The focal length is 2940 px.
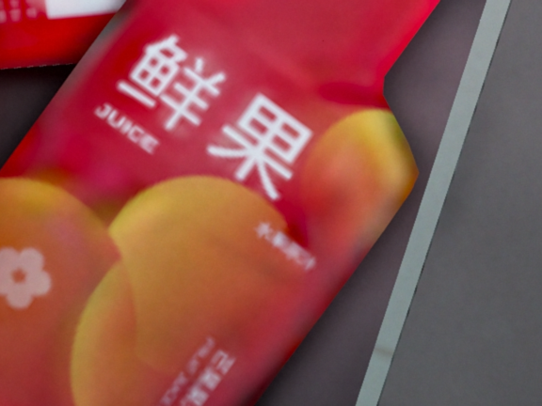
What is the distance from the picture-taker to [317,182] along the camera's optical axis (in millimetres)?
573

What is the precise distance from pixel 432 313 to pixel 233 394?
1.68 inches

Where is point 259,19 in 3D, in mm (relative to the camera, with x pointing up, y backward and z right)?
(36, -575, -2)

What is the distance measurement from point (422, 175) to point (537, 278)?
0.031 m

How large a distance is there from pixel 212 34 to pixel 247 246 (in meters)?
0.042

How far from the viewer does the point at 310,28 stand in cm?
57.6

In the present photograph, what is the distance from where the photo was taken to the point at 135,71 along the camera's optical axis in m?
0.571

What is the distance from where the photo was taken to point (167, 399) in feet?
1.853

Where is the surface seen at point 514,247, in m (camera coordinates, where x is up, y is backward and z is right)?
(-0.009, -0.580, 0.048)

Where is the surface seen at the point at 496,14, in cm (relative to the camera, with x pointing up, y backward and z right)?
(8.8, -136.2, 10.5)

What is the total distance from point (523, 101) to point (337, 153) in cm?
4.0

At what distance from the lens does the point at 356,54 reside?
1.892 ft

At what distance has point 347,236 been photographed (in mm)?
574

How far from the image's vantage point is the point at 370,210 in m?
0.575

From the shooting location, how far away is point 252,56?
57.4cm

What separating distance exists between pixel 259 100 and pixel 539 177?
5.8cm

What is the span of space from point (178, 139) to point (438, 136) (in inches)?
2.09

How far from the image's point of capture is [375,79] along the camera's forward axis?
1.892 ft
